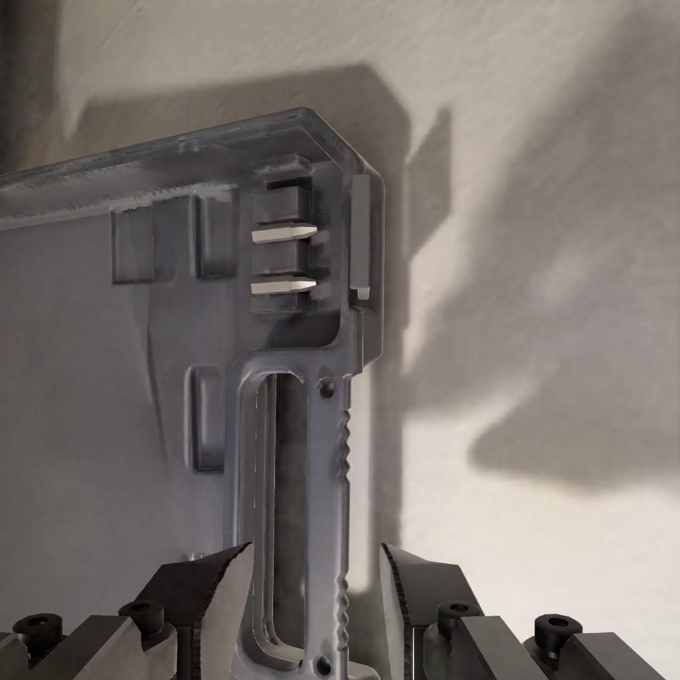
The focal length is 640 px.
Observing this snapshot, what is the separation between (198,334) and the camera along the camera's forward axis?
0.247 m

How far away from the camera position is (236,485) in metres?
0.202

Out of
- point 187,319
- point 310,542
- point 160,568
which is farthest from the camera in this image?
point 187,319

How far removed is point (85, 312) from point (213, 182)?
0.085m

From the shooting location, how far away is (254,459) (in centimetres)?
20.8

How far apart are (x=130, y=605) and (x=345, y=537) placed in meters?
0.099

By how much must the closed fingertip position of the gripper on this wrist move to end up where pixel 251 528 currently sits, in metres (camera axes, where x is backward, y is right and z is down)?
(-0.049, -0.023, 0.008)

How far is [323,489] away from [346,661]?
48 mm

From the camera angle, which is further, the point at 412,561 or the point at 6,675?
the point at 412,561

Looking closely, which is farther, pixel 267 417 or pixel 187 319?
pixel 187 319

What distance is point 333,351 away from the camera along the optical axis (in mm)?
188

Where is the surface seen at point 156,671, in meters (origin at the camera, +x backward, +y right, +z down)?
(-0.087, -0.025, 0.045)

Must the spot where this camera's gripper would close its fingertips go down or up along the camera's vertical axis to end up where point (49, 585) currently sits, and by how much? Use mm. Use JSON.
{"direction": "down", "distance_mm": 54}

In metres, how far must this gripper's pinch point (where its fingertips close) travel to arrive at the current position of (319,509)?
0.031

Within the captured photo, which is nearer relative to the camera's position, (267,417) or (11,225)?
(267,417)

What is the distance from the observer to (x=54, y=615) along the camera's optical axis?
3.49 inches

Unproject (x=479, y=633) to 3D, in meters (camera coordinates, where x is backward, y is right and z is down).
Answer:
(-0.076, 0.017, 0.035)

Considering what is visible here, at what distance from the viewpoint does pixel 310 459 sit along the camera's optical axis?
0.189 metres

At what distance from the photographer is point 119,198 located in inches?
10.65

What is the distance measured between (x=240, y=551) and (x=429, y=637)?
0.196 feet

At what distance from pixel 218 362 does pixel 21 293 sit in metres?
0.122

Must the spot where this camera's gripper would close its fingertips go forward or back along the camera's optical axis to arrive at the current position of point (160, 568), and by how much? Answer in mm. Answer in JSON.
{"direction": "back", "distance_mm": 36}

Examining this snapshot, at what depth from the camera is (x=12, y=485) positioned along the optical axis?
0.295 meters

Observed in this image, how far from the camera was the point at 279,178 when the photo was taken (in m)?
0.232

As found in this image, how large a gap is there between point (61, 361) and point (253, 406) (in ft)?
0.400

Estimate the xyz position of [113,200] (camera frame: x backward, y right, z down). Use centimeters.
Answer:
(-27.3, -9.6, -5.9)

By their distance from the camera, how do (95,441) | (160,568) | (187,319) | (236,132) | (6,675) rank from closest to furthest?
(6,675) < (160,568) < (236,132) < (187,319) < (95,441)
